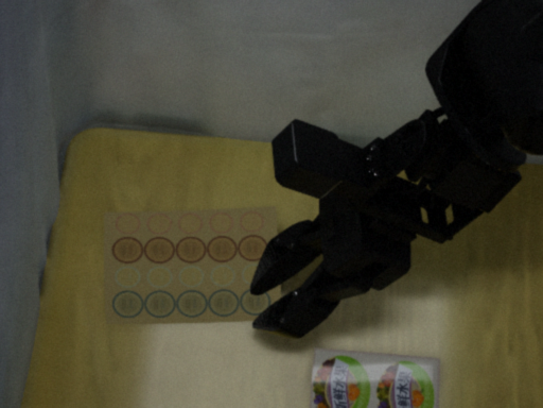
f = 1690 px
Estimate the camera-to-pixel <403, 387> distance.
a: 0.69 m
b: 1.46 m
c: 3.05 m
b
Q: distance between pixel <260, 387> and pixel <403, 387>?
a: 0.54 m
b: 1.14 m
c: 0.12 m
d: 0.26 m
c
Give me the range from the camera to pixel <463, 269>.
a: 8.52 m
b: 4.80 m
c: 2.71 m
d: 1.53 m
d
